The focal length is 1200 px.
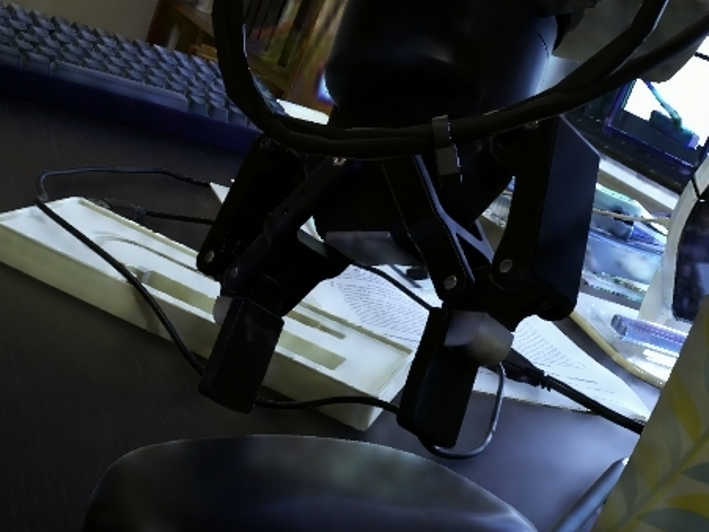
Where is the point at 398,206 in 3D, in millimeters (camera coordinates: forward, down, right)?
(382, -19, 14)

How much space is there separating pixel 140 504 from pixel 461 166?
14.6cm

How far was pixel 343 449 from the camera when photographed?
40.4 centimetres

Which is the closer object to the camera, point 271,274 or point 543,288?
point 543,288

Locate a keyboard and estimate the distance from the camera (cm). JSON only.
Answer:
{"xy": [115, 79], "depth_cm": 93.4}

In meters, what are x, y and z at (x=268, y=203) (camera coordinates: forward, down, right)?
(0.465, -0.024, -0.034)

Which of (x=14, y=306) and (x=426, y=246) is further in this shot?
(x=14, y=306)

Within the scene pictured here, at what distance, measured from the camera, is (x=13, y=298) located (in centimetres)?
53.4

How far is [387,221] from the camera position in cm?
39.2

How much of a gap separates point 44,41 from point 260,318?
0.581 m

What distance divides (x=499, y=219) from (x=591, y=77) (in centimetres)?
85.4

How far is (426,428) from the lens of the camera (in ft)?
1.152

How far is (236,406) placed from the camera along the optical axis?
0.421 m

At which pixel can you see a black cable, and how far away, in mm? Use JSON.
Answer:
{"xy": [63, 222], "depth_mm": 579}

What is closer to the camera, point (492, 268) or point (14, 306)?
point (492, 268)

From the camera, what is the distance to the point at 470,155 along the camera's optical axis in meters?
0.381

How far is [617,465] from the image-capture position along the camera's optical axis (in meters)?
0.605

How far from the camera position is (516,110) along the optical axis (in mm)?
273

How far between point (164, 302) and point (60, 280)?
5.3 centimetres
